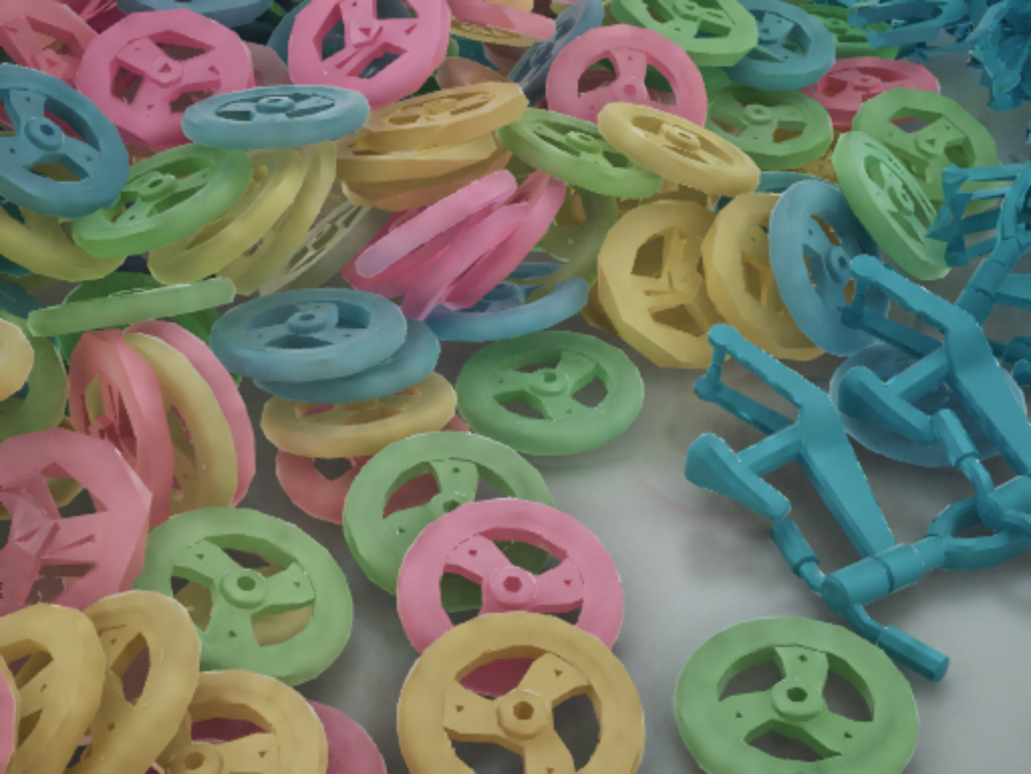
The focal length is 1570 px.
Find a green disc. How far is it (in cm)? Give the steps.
Position in the image: (715, 658)
Edges: (675, 694), (912, 694)
Apparent span = 912 - 675 = 237 px
Physical span ≈ 3.0 cm
Distance from the camera = focal length × physical span / apparent span = 1570 × 3.0 / 237 = 19.9 cm
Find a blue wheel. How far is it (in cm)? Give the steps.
Position in the image: (307, 117)
Edges: (181, 125), (370, 109)
Apparent span = √((370 - 181)² + (125 - 109)²) = 190 px
Physical span ≈ 3.0 cm
Distance from the camera = focal length × physical span / apparent span = 1570 × 3.0 / 190 = 24.8 cm
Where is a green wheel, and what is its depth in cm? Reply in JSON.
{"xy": [570, 430], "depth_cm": 24.2}
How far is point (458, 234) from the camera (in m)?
0.253
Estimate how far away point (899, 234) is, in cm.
26.3
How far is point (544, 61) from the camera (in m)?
0.309
